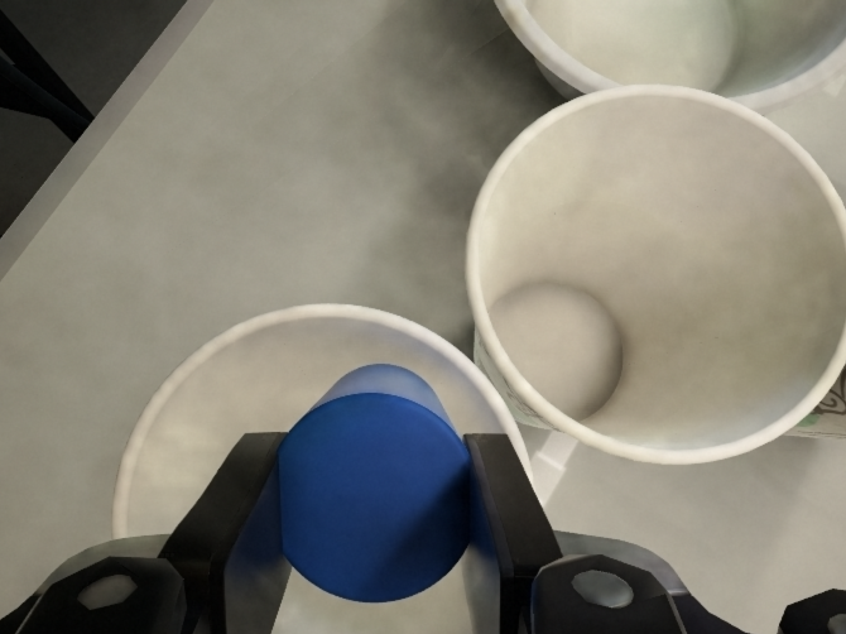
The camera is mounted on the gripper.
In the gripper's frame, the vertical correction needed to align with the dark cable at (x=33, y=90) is 0.109 m up.
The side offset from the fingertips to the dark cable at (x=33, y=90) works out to 0.229 m left.
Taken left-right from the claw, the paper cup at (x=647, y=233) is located 0.082 m right.
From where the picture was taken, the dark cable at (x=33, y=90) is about 0.399 m away.
